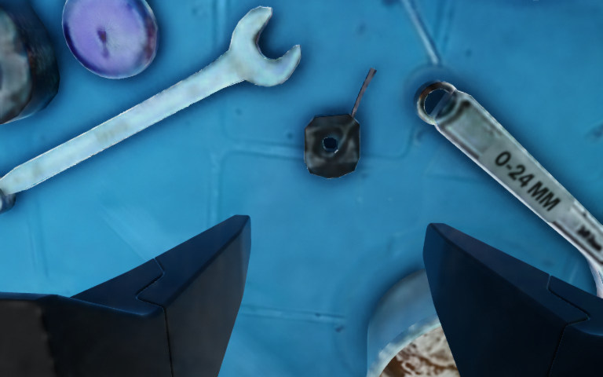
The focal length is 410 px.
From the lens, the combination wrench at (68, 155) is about 192 mm away.
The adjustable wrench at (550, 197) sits 188 mm from the camera.
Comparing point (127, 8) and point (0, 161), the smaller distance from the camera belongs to point (127, 8).
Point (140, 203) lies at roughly 209 mm from the camera.
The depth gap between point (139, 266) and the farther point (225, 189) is 134 mm.
